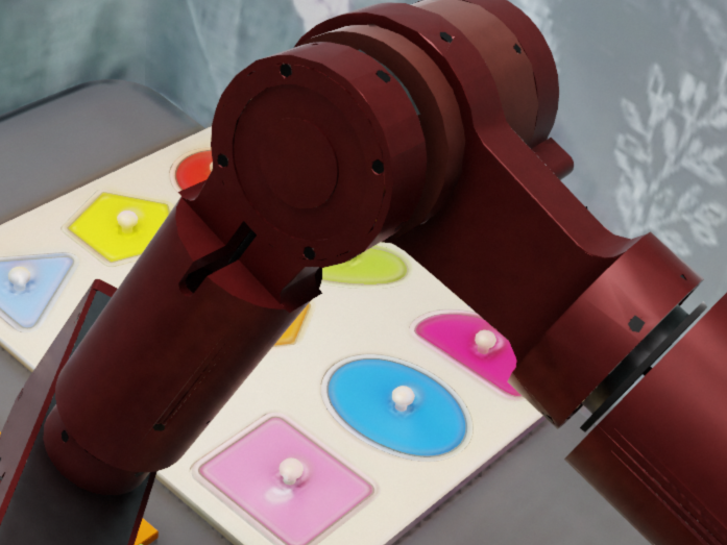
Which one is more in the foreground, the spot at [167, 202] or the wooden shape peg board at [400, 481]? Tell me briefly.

Closer: the wooden shape peg board at [400, 481]

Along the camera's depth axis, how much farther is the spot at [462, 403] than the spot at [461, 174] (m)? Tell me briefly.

0.337 m behind.

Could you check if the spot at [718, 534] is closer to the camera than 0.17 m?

nope

